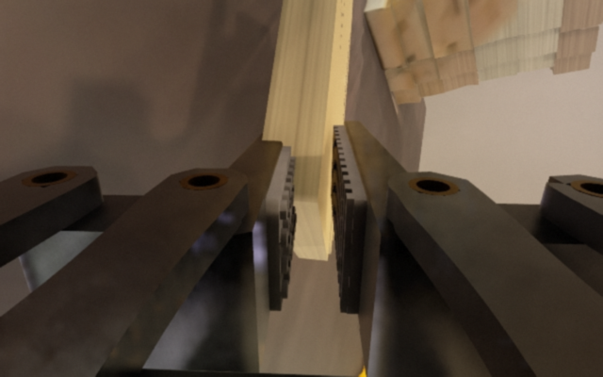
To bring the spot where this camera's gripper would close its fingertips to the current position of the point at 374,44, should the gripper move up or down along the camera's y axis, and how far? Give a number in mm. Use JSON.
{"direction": "up", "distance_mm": 219}

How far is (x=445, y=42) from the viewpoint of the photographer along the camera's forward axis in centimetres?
54.4

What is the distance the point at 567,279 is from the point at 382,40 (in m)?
0.60

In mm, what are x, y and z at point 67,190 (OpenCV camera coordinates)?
(-28, 0, 44)

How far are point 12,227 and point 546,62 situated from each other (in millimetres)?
707

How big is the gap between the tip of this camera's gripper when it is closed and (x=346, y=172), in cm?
4.0

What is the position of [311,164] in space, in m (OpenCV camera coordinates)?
(0.002, -0.005, 0.081)

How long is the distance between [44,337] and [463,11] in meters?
0.59

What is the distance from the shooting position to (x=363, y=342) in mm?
57

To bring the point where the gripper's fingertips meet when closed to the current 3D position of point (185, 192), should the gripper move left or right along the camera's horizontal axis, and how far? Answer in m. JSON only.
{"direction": "left", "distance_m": 0.018}

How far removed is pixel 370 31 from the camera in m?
0.56

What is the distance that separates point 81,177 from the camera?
4.8 centimetres

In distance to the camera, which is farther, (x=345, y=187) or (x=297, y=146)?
(x=297, y=146)

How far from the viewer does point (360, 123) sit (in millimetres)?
101

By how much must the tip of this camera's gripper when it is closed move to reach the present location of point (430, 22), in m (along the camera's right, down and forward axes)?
(0.177, -0.227, 0.414)

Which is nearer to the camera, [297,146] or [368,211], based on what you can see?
[368,211]

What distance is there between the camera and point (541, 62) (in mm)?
578

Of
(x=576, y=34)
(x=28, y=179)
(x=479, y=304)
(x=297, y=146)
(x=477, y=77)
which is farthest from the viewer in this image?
(x=477, y=77)

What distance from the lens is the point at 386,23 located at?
54.6 cm

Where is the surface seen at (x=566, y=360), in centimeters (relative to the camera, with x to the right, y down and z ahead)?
(1.5, 1.0, 2.1)

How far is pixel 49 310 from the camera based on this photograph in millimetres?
25

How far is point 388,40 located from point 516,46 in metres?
0.18

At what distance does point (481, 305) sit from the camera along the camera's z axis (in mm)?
26

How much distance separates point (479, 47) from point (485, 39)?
2.9 centimetres

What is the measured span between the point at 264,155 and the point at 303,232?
4.6 centimetres

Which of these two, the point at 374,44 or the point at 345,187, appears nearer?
the point at 345,187

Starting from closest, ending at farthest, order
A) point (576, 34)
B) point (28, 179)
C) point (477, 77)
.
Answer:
point (28, 179)
point (576, 34)
point (477, 77)
